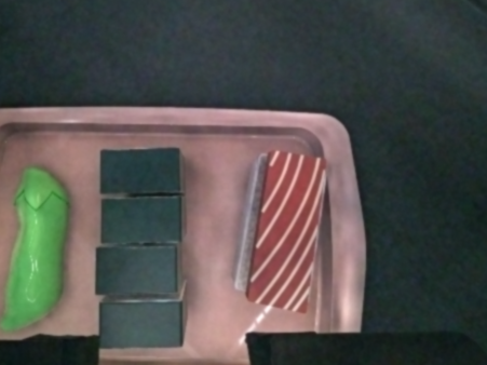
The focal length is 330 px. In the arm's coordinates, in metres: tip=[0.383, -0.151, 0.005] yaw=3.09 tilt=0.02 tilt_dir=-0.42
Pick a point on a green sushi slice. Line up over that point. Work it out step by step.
Green sushi slice: pixel (160, 228)
Where the gripper would land: (178, 315)
Offset right in the image ~ -0.009 m
Offset up in the image ~ 0.039 m
Image right, in the arm's axes = (cos(yaw), sin(yaw)) = (cos(3.09), sin(3.09)) = (-0.999, 0.052)
Image up, in the arm's axes = (-sin(yaw), cos(yaw)) = (-0.052, -0.999)
Move = offset right * image right + offset up * image up = -0.009 * (-0.999, 0.052) + 0.039 * (-0.052, -0.999) = (0.007, -0.039) m
Goal = tip + move = (0.383, -0.151) + (0.007, -0.039) = (0.390, -0.190) m
Distance to move = sqrt(0.007**2 + (-0.039)**2) = 0.040 m
Lined up to begin with (within 0.02 m)? 0.040 >= 0.02, so no
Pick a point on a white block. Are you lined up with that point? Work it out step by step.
White block: pixel (243, 274)
Where the gripper would land: (178, 315)
Offset right in the image ~ 0.030 m
Offset up in the image ~ 0.014 m
Image right, in the arm's axes = (cos(yaw), sin(yaw)) = (cos(3.09), sin(3.09)) = (-0.999, 0.052)
Image up, in the arm's axes = (-sin(yaw), cos(yaw)) = (-0.052, -0.999)
Move = offset right * image right + offset up * image up = 0.030 * (-0.999, 0.052) + 0.014 * (-0.052, -0.999) = (-0.031, -0.012) m
Goal = tip + move = (0.383, -0.151) + (-0.031, -0.012) = (0.352, -0.163) m
Distance to move = sqrt((-0.031)**2 + (-0.012)**2) = 0.033 m
Lined up (within 0.02 m)? 0.033 >= 0.02, so no
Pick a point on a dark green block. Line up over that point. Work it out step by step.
Dark green block: pixel (124, 174)
Where the gripper would land: (178, 315)
Offset right in the image ~ -0.026 m
Offset up in the image ~ 0.064 m
Image right, in the arm's axes = (cos(yaw), sin(yaw)) = (cos(3.09), sin(3.09)) = (-0.999, 0.052)
Image up, in the arm's axes = (-sin(yaw), cos(yaw)) = (-0.052, -0.999)
Move = offset right * image right + offset up * image up = -0.026 * (-0.999, 0.052) + 0.064 * (-0.052, -0.999) = (0.023, -0.065) m
Goal = tip + move = (0.383, -0.151) + (0.023, -0.065) = (0.406, -0.216) m
Distance to move = sqrt(0.023**2 + (-0.065)**2) = 0.069 m
Lined up to begin with (within 0.02 m)? 0.069 >= 0.02, so no
